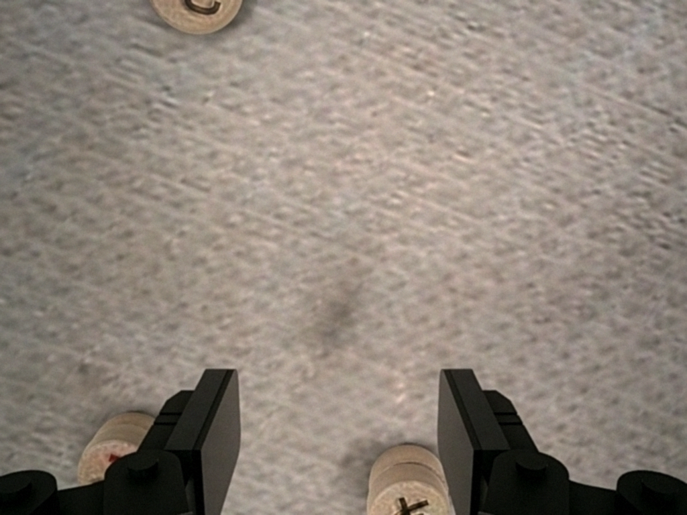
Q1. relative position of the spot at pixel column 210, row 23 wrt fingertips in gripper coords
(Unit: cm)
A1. Looks like 3.4 cm to the left, 8.8 cm up and 4.7 cm forward.

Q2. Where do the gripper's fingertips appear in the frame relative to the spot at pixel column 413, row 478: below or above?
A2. The gripper's fingertips appear above the spot at pixel column 413, row 478 in the frame.

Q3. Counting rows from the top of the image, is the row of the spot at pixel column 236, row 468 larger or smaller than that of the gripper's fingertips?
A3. The row number is larger for the spot at pixel column 236, row 468.

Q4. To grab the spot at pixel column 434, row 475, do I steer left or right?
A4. Should be right.

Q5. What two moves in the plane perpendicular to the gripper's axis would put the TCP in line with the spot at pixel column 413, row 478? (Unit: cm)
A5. The alignment correction needed for the spot at pixel column 413, row 478 in the tool frame is 2.2 cm to the right and 4.1 cm down.

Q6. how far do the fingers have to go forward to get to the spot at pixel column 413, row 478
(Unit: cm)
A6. About 3.7 cm, forward only.

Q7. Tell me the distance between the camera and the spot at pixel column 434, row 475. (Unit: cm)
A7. 20.1 cm.

